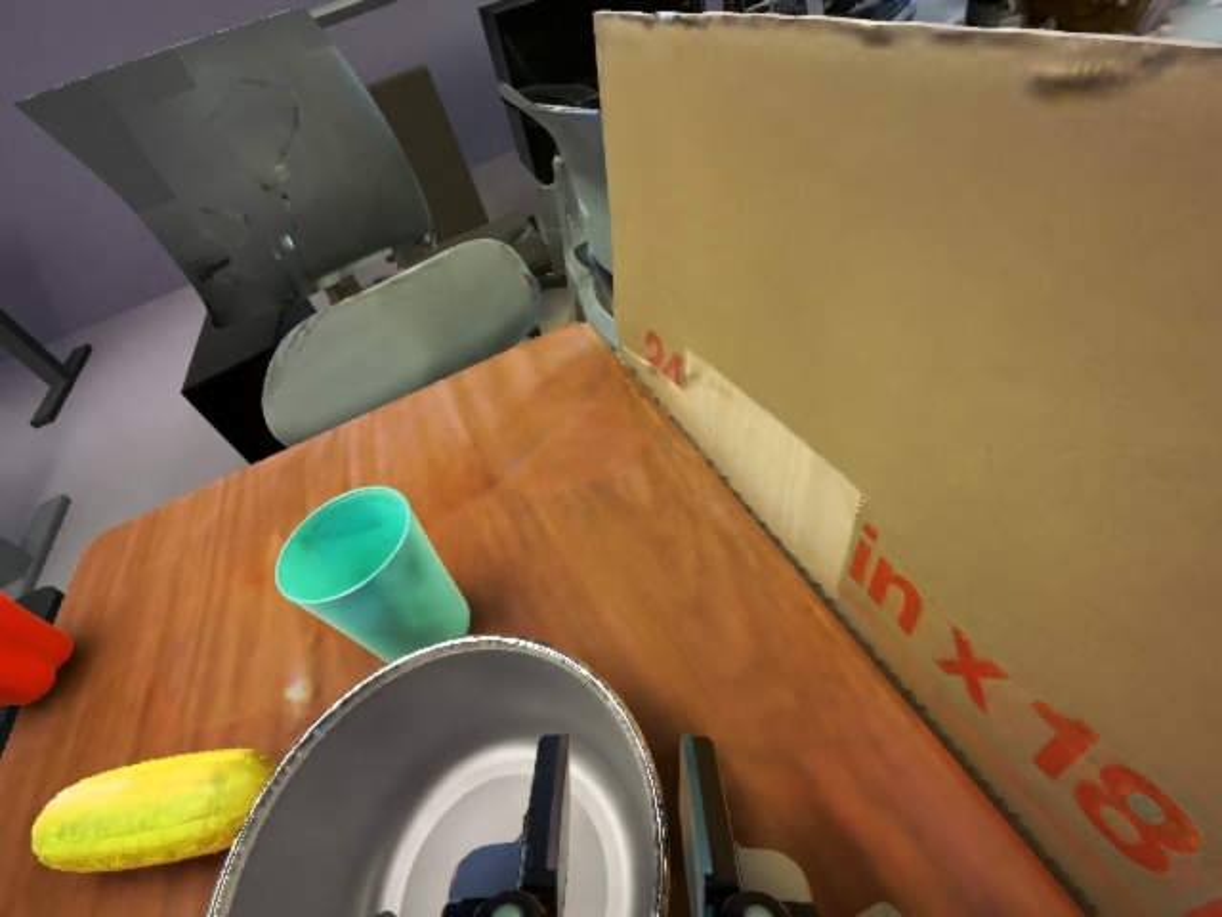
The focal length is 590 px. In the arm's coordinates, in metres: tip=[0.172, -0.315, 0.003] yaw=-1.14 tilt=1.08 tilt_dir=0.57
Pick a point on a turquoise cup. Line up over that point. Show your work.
Turquoise cup: at (392, 606)
Going straight down, the gripper lands at: (649, 802)
Offset right in the image ≈ -0.084 m
Offset up in the image ≈ 0.061 m
Image right, in the arm's axes = (cos(yaw), sin(yaw)) = (cos(-1.14), sin(-1.14)) = (0.418, -0.909)
Image up, in the arm's axes = (-sin(yaw), cos(yaw)) = (0.909, 0.418)
Move = offset right × image right + offset up × image up = -0.084 × (0.418, -0.909) + 0.061 × (0.909, 0.418) = (0.020, 0.102) m
Target = tip + move = (0.172, -0.315) + (0.020, 0.102) = (0.192, -0.213) m
Length of the move = √(0.020² + 0.102²) = 0.104 m
Lined up already (within 0.02 m)? 0.104 ≥ 0.02, so no
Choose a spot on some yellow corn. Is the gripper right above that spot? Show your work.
Yellow corn: at (163, 807)
Going straight down, the gripper lands at: (649, 802)
Offset right in the image ≈ -0.161 m
Offset up in the image ≈ 0.008 m
Image right, in the arm's axes = (cos(yaw), sin(yaw)) = (cos(-1.14), sin(-1.14)) = (0.418, -0.909)
Image up, in the arm's axes = (-sin(yaw), cos(yaw)) = (0.909, 0.418)
Move = offset right × image right + offset up × image up = -0.161 × (0.418, -0.909) + 0.008 × (0.909, 0.418) = (-0.060, 0.150) m
Target = tip + move = (0.172, -0.315) + (-0.060, 0.150) = (0.112, -0.165) m
Length of the move = √((-0.060)² + 0.150²) = 0.162 m
Lined up (within 0.02 m)? 0.162 ≥ 0.02, so no
